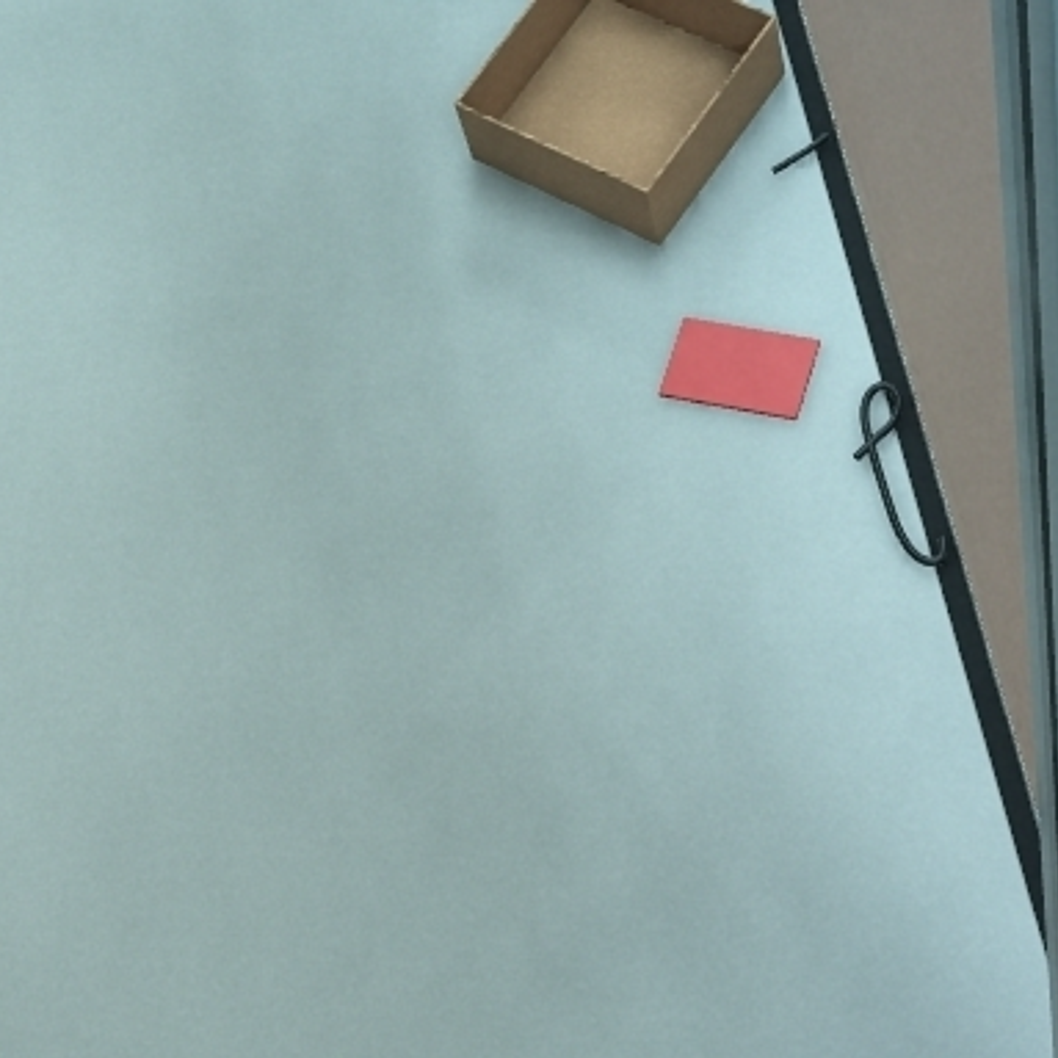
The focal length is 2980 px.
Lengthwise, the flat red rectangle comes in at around 0.1 m.
